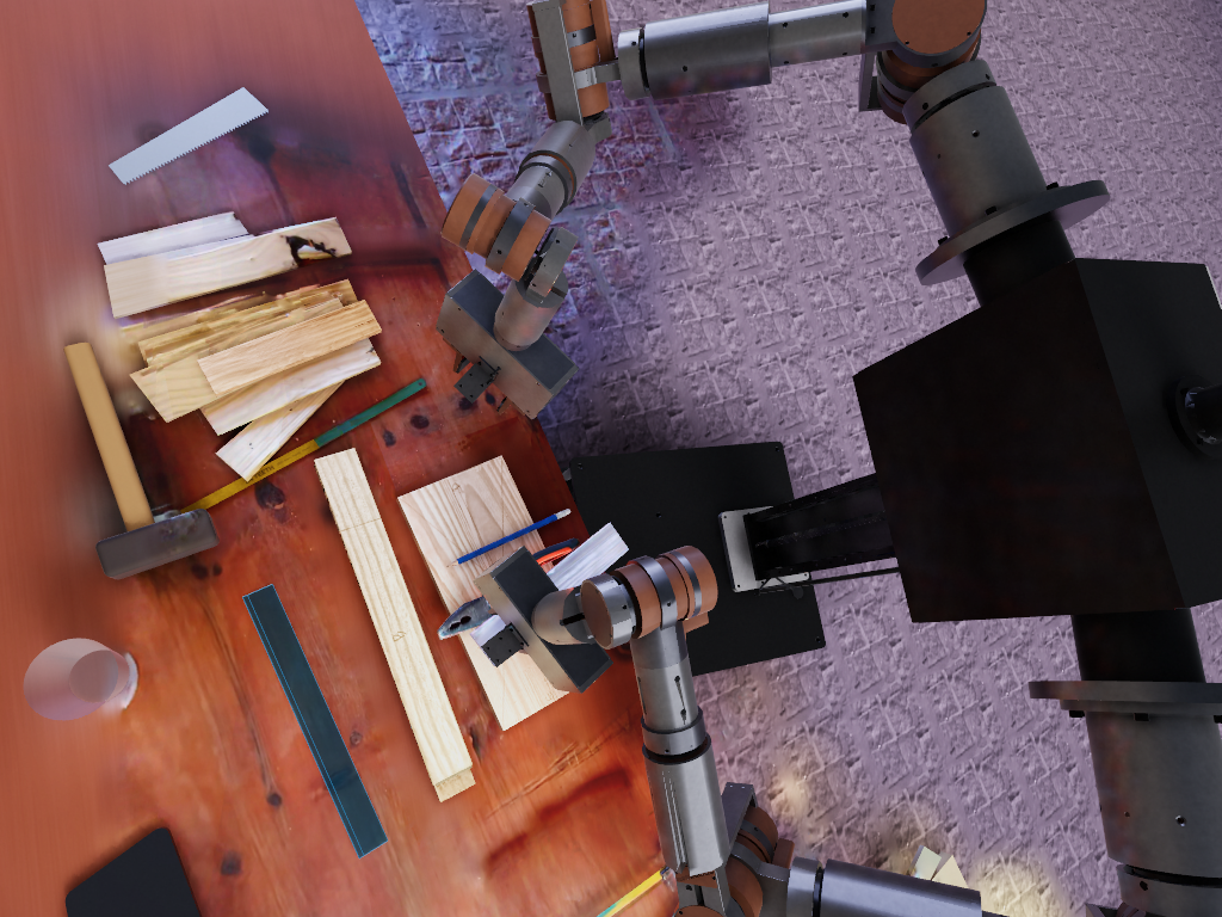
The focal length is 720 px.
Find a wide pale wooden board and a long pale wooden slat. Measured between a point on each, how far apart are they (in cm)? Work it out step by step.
Wide pale wooden board: at (494, 509), depth ≈ 91.3 cm
Long pale wooden slat: at (409, 659), depth ≈ 83.1 cm
Gap across the image ≈ 18.8 cm
Depth gap = 91.3 - 83.1 = 8.2 cm
Total distance = √(gap across the image² + depth gap²) = √(18.8² + 8.2²) = 20.5 cm
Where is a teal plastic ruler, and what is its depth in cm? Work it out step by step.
Location: (370, 828)
Edge pixels: (257, 590), (373, 850)
Span in the image = √((373 - 257)² + (850 - 590)²) = 285 px
Real span ≈ 31.3 cm
Depth = focal length × real span / span in the image = 720 × 31.3 / 285 = 79.1 cm
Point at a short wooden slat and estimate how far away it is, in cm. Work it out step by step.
Location: (351, 321)
Edge pixels: (206, 378), (373, 315)
Span in the image = √((373 - 206)² + (378 - 315)²) = 178 px
Real span ≈ 20.3 cm
Depth = focal length × real span / span in the image = 720 × 20.3 / 178 = 82.1 cm
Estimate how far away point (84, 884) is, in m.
0.69
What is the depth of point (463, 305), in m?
0.71
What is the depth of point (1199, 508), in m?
0.57
